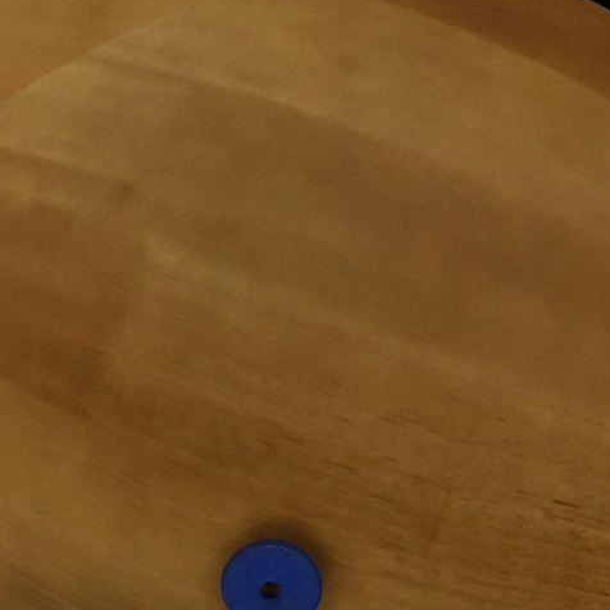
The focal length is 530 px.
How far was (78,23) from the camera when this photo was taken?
0.736ft

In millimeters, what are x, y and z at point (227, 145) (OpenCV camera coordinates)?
(-32, -67, 213)

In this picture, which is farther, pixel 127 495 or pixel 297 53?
pixel 297 53

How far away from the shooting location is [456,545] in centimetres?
18.9

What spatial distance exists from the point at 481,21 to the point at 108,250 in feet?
0.678

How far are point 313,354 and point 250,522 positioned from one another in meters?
0.069

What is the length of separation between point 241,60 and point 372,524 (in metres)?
0.204

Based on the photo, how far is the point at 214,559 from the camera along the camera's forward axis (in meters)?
0.187

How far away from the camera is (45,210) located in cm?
20.8

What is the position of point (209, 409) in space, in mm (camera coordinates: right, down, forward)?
(-36, 40, 196)

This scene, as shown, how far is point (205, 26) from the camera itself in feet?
0.734

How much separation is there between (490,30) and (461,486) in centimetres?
21.1

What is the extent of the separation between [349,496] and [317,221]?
0.108m

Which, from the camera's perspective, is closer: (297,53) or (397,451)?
(397,451)

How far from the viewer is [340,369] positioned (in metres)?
0.199

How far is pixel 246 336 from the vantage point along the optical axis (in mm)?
201

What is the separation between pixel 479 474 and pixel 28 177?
0.230 m

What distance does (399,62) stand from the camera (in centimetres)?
22.2

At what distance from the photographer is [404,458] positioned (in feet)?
0.637

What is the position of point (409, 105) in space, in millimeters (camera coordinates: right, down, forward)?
(46, -87, 218)

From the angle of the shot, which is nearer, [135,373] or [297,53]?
[135,373]
